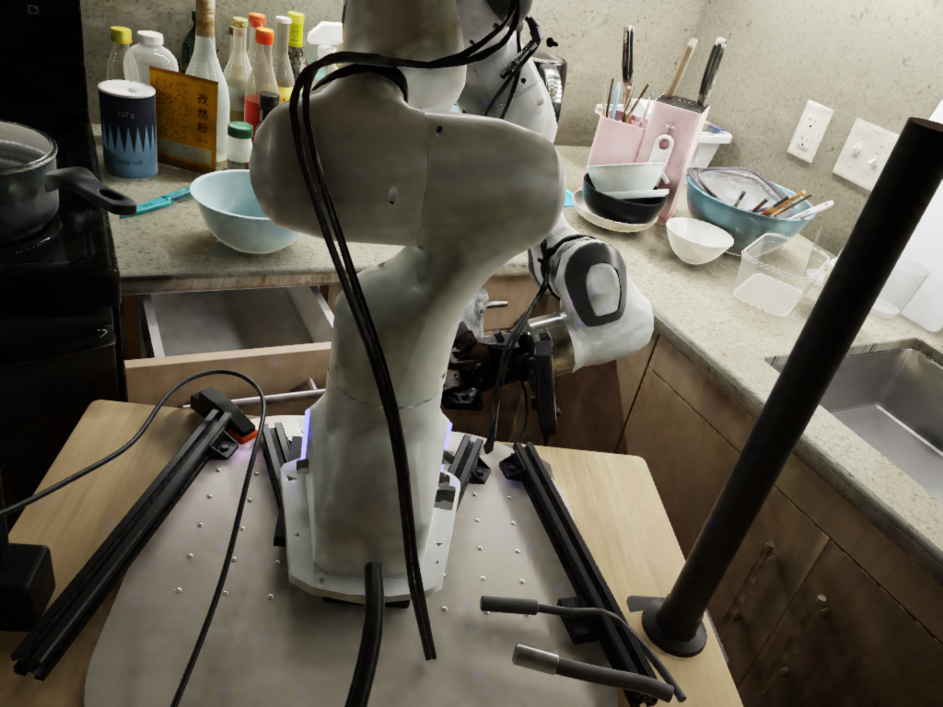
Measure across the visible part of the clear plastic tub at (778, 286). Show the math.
Actual size ~ 13.7 cm
Edge pixels: (741, 258), (810, 288)
Size in pixels = sqrt((810 - 741)**2 + (288 - 258)**2) = 75 px
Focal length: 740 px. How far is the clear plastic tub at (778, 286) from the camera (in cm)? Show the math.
Depth = focal length * actual size / size in pixels = 740 * 13.7 / 75 = 135.2 cm
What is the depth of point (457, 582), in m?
0.73
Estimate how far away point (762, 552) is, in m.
1.05
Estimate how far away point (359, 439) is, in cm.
66.8
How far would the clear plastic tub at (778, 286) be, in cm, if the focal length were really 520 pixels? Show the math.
Depth = focal length * actual size / size in pixels = 520 * 13.7 / 75 = 95.0 cm
